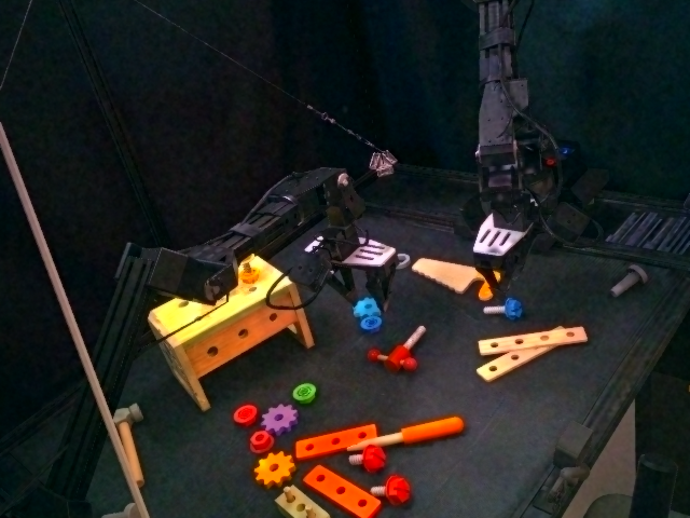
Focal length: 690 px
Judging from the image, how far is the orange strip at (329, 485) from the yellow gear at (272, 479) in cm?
7.8
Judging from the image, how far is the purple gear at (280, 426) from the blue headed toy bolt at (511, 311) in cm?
38.5
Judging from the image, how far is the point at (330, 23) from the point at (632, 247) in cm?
75.6
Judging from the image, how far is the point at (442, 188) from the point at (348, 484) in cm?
80.3
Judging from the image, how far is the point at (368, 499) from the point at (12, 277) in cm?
62.5
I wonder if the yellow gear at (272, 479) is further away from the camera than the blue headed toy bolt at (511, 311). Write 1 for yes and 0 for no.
0
